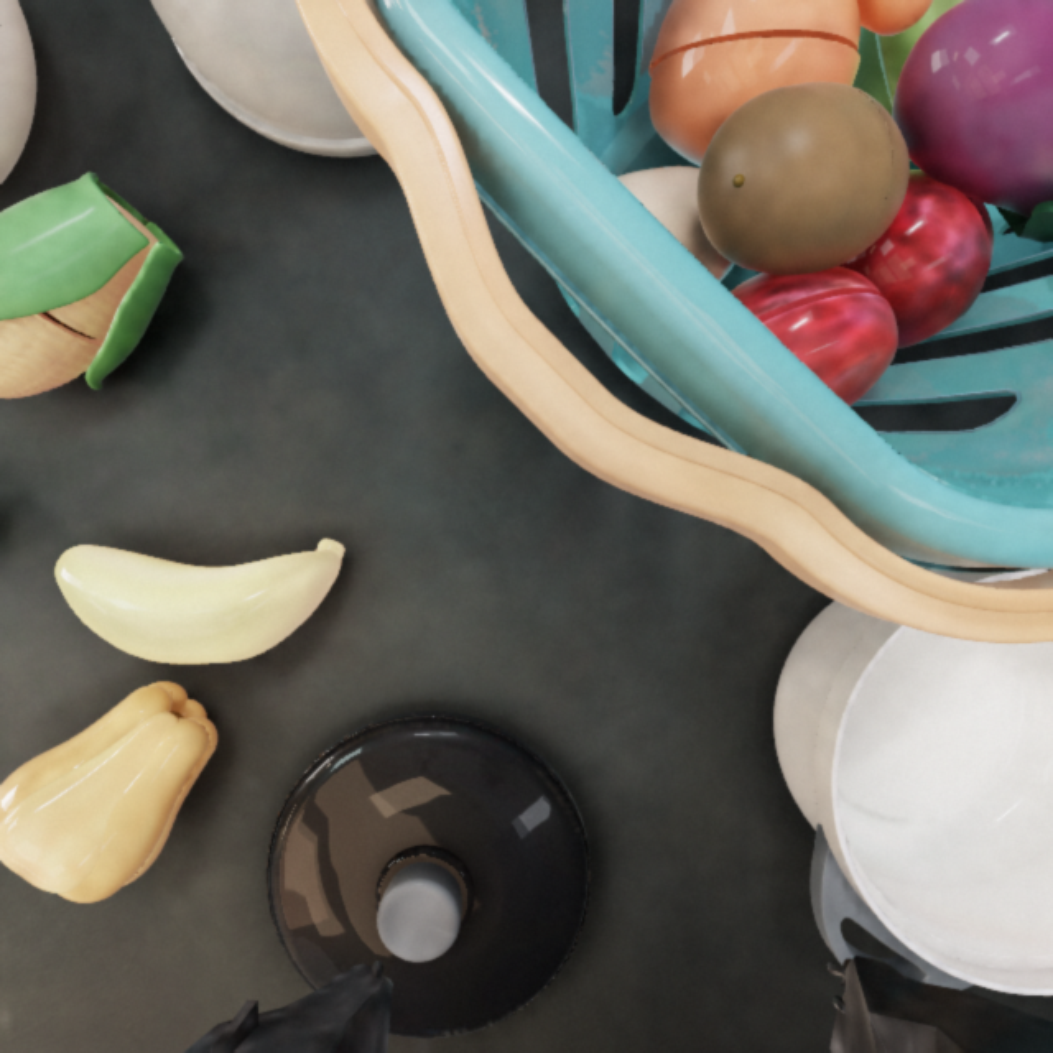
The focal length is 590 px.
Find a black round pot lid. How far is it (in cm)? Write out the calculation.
Location: (484, 813)
Endpoints: (290, 791), (572, 953)
Apparent size = √((572 - 290)² + (953 - 791)²) = 325 px
Actual size ≈ 11.2 cm
Distance from the camera = focal length × actual size / apparent size = 590 × 11.2 / 325 = 20.3 cm
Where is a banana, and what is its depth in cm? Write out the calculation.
Location: (176, 598)
Endpoints: (200, 566), (202, 662)
Apparent size = √((202 - 200)² + (662 - 566)²) = 96 px
Actual size ≈ 3.1 cm
Distance from the camera = focal length × actual size / apparent size = 590 × 3.1 / 96 = 19.1 cm
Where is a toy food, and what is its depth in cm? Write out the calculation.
Location: (64, 815)
Endpoints: (72, 738), (153, 861)
Apparent size = √((153 - 72)² + (861 - 738)²) = 147 px
Actual size ≈ 4.7 cm
Distance from the camera = focal length × actual size / apparent size = 590 × 4.7 / 147 = 18.9 cm
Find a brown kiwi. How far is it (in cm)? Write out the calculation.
Location: (797, 199)
Endpoints: (697, 178), (907, 178)
Apparent size = 907 - 697 = 210 px
Actual size ≈ 5.2 cm
Distance from the camera = focal length × actual size / apparent size = 590 × 5.2 / 210 = 14.6 cm
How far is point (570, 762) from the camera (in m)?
0.22
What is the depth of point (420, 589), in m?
0.22
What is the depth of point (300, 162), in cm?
21.4
